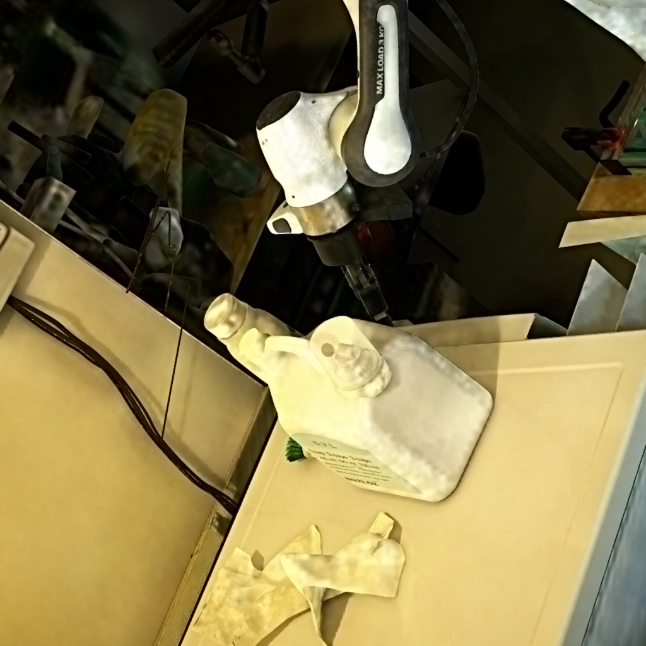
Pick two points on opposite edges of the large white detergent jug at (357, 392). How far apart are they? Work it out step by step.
Physical span ≈ 29.8 cm
Opposite edges: (266, 338), (468, 459)
Span in pixels = sqrt((468 - 266)^2 + (459 - 338)^2) = 235 px
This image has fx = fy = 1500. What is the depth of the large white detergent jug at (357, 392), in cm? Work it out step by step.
Distance = focal length * physical span / span in pixels = 1500 * 29.8 / 235 = 190.2 cm
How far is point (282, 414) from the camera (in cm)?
191.8
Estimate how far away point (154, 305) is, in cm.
254.5
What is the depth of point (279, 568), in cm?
205.5
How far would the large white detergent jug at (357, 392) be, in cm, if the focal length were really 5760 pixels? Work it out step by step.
Distance = focal length * physical span / span in pixels = 5760 * 29.8 / 235 = 730.4 cm
